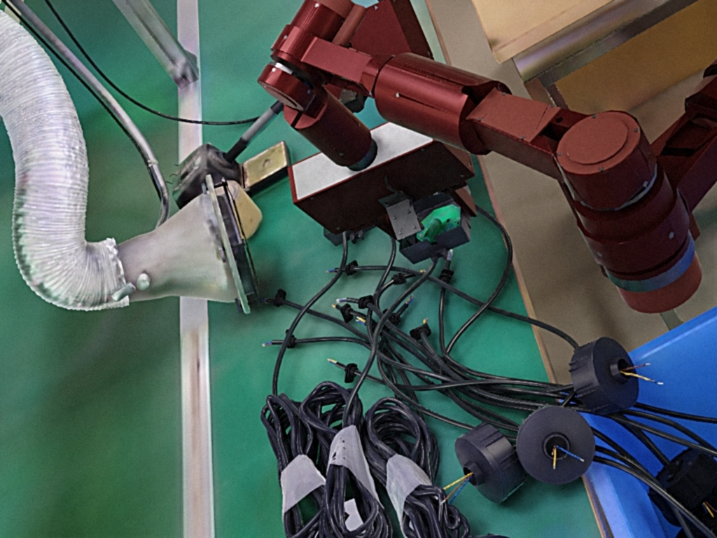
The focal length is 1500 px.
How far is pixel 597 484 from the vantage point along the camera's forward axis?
1.362m

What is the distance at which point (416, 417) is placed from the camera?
1.517m

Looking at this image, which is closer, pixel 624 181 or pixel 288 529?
pixel 624 181

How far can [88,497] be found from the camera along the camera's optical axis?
1766 millimetres

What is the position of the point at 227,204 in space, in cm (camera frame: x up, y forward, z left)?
(7.8, 180.8, 15.8)

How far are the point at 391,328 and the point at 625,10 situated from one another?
0.821m

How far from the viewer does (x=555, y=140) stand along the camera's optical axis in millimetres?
1123

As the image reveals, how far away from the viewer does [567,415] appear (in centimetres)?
135.2

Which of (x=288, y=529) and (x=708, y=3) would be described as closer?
(x=288, y=529)

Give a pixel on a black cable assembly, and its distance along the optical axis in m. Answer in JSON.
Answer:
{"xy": [380, 427], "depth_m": 1.538}

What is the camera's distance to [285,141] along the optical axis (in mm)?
2136

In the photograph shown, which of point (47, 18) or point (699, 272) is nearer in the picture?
point (699, 272)

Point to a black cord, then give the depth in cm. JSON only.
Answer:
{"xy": [481, 469], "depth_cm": 137.6}

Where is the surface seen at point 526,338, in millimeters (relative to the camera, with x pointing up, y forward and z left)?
(-72, 1554, -174)

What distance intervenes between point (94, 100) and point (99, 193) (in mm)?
332

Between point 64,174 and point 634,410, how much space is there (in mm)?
729

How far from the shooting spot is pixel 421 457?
1.476 metres

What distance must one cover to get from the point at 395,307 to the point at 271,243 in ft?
1.206

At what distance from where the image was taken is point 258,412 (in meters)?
1.707
